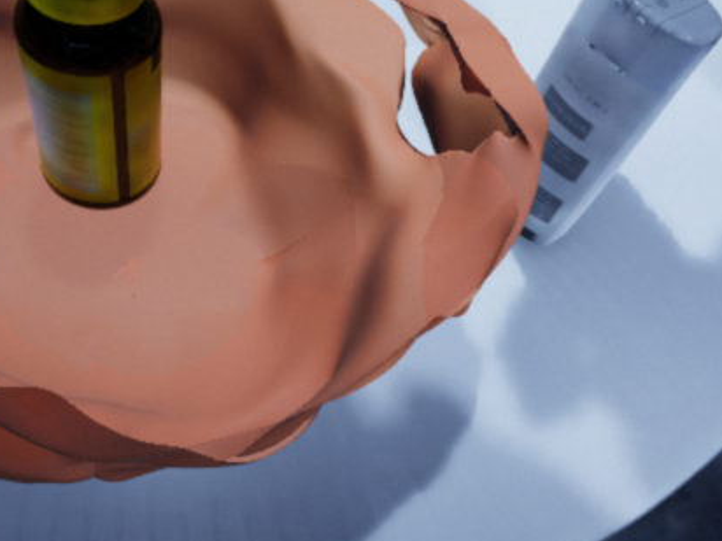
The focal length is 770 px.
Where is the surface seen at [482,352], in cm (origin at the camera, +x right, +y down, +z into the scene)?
(4.8, 3.4, 31.7)

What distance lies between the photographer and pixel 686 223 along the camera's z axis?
383mm

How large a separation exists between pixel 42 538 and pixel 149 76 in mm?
161

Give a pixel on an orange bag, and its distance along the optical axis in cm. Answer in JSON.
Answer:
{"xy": [307, 221], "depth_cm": 30.7}

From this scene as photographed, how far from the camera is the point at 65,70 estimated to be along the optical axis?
9.61 inches

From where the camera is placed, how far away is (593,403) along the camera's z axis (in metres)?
0.316

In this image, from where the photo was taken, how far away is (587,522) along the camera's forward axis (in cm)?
28.7

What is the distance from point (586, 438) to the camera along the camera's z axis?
306 millimetres

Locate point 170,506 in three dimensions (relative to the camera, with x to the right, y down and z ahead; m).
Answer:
(-0.066, 0.081, 0.254)

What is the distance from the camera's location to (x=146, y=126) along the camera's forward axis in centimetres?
28.3

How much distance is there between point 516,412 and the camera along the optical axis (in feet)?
1.002

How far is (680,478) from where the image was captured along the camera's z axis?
307 millimetres
